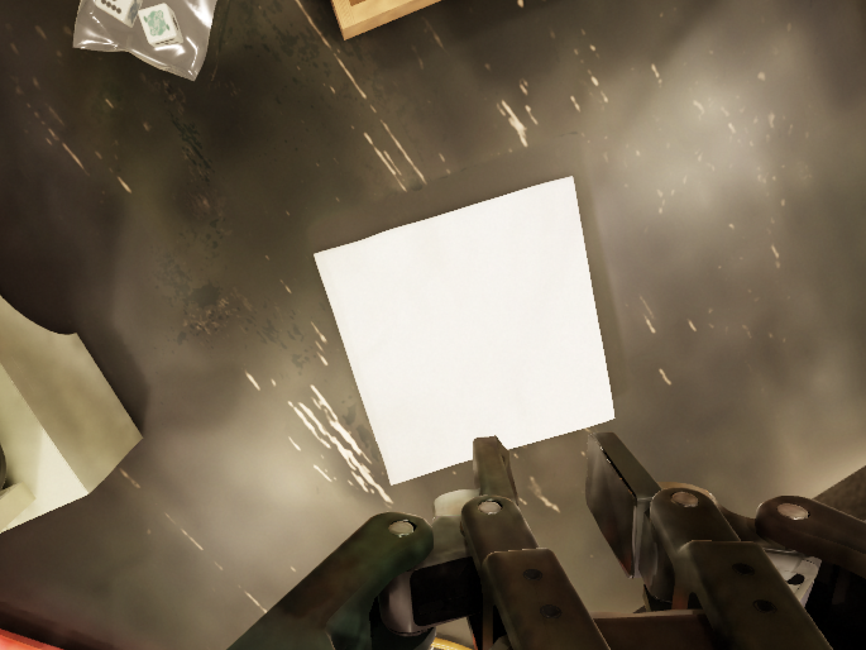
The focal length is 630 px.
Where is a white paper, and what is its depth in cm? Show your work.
Position in the image: (530, 353)
Edges: (352, 369), (592, 297)
Span in the image = √((592 − 352)² + (369 − 297)²) = 251 px
Real span ≈ 16.5 cm
Distance from the camera = focal length × real span ÷ span in the image = 630 × 16.5 ÷ 251 = 41.4 cm
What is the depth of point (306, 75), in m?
0.358
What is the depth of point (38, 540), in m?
0.446
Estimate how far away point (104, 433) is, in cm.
38.3
